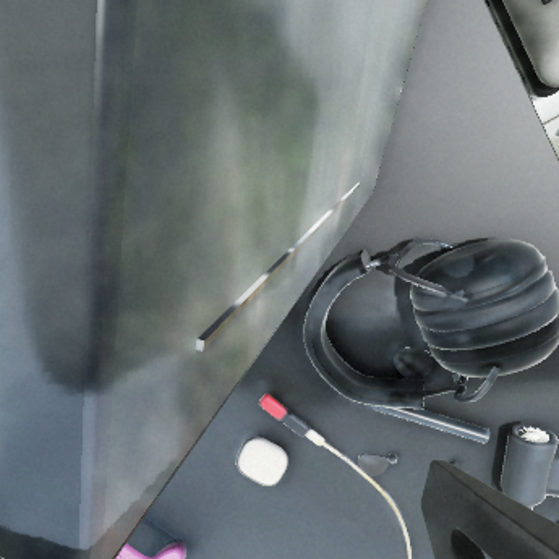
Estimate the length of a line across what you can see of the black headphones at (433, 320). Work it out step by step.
Physical size ~ 14.5 cm
Opposite edges: (424, 238), (441, 393)
Size in pixels = sqrt((441 - 424)**2 + (393 - 238)**2) = 156 px
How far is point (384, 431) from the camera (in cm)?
54.2
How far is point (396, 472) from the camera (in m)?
0.56
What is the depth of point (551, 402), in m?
0.47
